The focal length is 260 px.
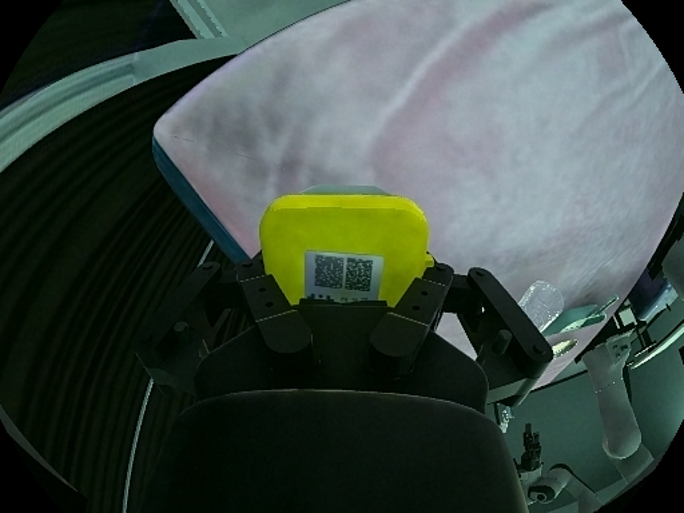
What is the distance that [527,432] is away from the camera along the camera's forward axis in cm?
60.9

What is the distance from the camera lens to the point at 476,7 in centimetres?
10.0

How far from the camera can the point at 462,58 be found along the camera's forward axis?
131mm

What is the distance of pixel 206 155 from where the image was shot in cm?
19.4

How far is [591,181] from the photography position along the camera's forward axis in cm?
18.0

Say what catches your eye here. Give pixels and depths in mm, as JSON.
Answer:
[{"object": "green dustpan", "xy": [581, 314], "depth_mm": 338}]

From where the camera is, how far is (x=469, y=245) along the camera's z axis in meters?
0.26

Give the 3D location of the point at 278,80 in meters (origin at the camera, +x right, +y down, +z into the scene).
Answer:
(-0.045, -0.125, 0.153)

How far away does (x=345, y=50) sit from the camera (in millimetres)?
137

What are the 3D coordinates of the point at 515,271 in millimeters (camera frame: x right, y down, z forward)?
(227, 20, 290)

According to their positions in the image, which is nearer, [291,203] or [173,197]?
[291,203]

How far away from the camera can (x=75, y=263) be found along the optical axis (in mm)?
216

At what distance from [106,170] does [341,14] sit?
0.37m

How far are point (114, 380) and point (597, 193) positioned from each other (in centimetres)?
71.3

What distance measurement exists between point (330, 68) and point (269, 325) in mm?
169

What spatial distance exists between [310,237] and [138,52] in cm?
53.3

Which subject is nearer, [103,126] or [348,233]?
[348,233]

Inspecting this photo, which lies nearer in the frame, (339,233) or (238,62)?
(339,233)
